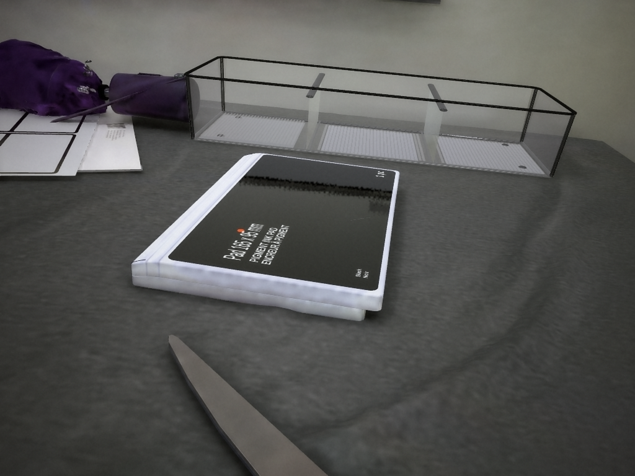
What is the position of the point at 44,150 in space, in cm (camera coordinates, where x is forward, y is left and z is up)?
(44.8, 20.8, 6.6)

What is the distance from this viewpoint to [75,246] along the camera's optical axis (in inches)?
12.46

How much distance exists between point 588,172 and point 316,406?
41.9 centimetres

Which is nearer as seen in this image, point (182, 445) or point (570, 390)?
point (182, 445)

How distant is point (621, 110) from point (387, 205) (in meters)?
0.414

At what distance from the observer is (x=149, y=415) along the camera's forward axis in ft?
0.674

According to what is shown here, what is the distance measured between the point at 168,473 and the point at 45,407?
0.182ft

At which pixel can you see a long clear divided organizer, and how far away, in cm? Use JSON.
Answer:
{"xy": [300, 98], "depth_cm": 49.0}

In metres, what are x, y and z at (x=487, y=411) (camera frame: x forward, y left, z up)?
(0.222, -0.064, -0.066)

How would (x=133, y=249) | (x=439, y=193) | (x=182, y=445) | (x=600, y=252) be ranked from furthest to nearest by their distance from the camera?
(x=439, y=193), (x=600, y=252), (x=133, y=249), (x=182, y=445)

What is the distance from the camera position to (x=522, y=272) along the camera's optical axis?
13.16 inches

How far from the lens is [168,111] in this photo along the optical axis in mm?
530

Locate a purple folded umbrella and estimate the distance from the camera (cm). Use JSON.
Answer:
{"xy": [64, 92], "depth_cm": 53.1}

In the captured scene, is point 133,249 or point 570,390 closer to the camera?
point 570,390

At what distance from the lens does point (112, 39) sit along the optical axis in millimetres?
663

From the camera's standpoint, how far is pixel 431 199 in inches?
17.05

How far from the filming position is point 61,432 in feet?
0.638

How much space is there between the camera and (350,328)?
0.869 ft

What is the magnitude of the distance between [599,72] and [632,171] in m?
0.138
